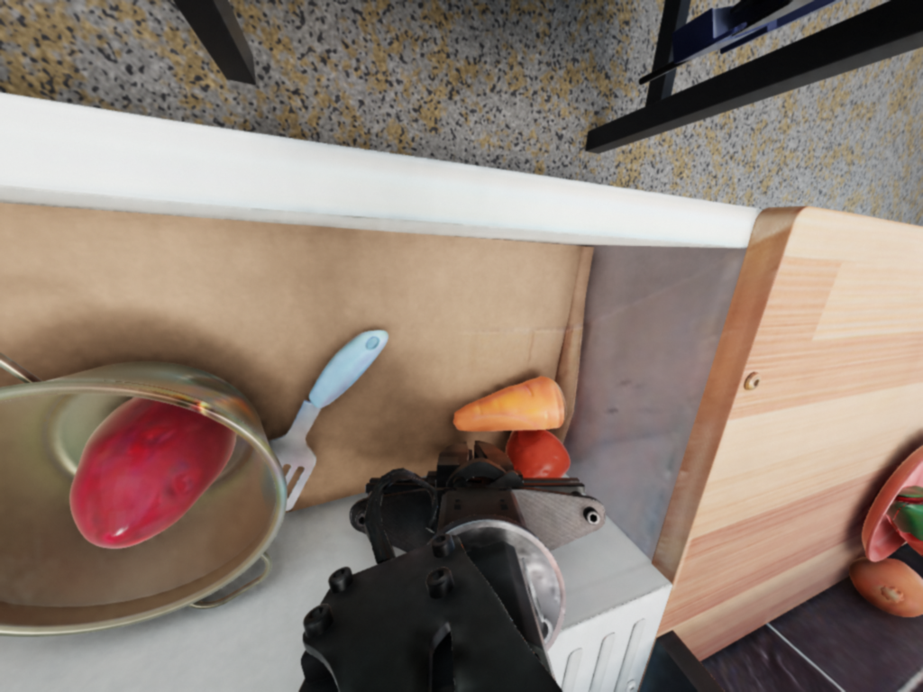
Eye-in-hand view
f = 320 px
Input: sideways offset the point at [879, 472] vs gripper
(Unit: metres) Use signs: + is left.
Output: -0.255
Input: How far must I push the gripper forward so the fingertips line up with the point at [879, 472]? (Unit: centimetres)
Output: 1.3
